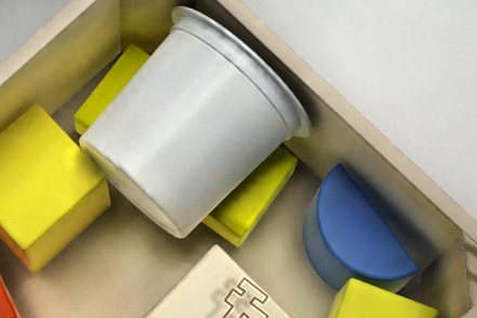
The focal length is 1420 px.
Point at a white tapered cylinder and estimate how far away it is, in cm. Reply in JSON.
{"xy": [206, 116], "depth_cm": 36.4}
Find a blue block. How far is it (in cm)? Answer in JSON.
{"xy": [347, 226], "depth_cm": 38.5}
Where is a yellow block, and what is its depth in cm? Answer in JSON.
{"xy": [44, 183], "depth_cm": 38.5}
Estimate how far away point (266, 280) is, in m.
0.409
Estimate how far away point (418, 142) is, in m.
0.427
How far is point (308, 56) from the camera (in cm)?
43.4
